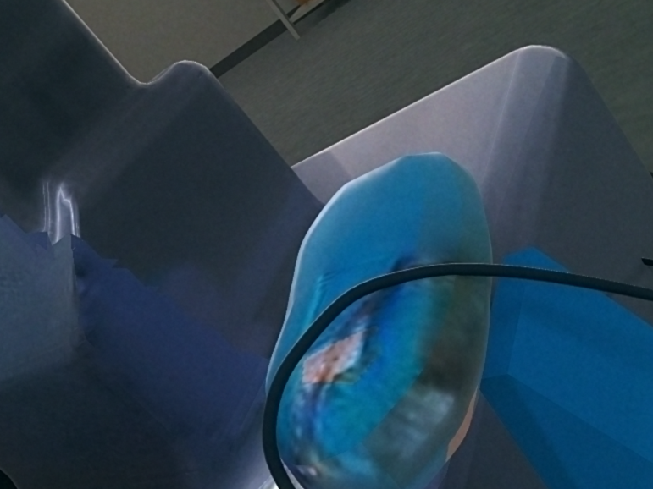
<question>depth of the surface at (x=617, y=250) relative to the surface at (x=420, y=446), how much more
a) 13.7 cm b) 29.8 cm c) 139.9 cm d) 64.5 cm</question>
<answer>b</answer>
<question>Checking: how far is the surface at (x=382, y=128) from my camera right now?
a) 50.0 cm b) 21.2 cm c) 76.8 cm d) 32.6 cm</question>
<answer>c</answer>
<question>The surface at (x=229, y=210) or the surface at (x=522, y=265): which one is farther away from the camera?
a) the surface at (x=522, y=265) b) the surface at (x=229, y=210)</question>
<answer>b</answer>
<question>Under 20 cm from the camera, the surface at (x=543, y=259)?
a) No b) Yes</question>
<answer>a</answer>
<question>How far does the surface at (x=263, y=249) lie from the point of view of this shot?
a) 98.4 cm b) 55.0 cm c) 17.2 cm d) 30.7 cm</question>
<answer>b</answer>
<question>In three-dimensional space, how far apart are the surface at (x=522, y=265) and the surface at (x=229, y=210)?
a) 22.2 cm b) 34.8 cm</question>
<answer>a</answer>
